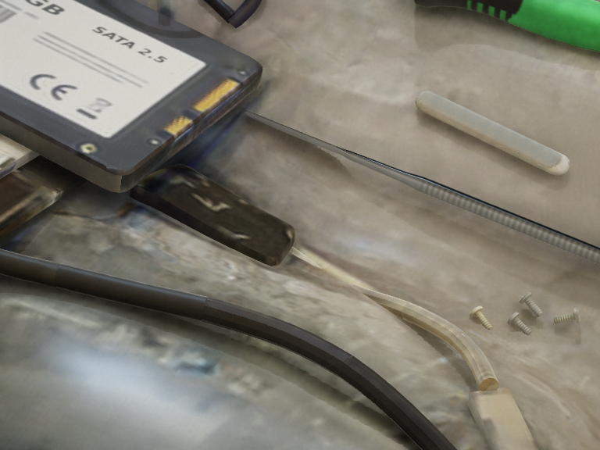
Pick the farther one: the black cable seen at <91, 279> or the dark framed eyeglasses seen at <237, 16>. The dark framed eyeglasses
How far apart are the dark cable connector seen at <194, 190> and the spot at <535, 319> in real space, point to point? Roughly 9.3 cm
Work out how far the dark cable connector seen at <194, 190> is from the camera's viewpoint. Roughly 51.0 cm
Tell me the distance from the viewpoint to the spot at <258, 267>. Roughly 49.5 cm
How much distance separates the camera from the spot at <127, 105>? Roughly 51.4 cm
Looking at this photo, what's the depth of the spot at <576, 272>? Roughly 50.6 cm
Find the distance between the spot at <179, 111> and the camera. Roughly 51.6 cm
